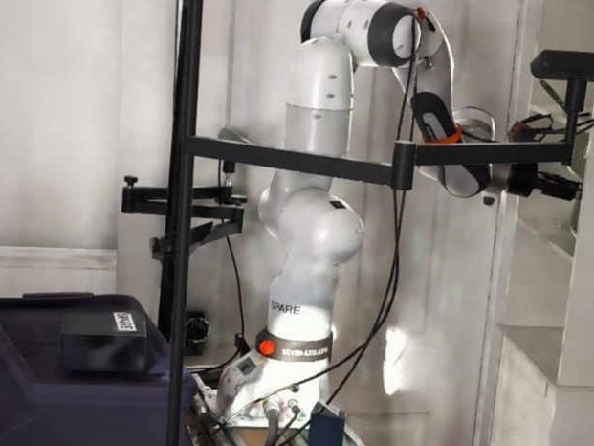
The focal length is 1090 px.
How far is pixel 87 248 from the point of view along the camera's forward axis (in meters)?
2.48

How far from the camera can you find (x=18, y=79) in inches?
93.75

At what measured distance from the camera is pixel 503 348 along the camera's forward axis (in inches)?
95.67

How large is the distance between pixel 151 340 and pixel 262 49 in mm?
803

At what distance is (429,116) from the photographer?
1.93m

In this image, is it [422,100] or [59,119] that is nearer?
[422,100]

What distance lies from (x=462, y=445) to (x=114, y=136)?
113.7 cm

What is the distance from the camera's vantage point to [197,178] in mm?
2400

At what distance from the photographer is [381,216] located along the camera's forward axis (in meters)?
2.51

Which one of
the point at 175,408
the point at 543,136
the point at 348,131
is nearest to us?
the point at 175,408

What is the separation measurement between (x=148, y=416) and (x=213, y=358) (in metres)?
0.87

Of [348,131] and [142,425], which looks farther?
[348,131]

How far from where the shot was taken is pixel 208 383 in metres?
2.07

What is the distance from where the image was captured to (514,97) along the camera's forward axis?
250.0 centimetres

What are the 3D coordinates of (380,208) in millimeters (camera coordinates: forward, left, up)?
(2508, -192, 34)

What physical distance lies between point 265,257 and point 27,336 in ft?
2.53

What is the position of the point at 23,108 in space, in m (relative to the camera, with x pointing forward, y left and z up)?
(2.396, 0.603, 0.252)
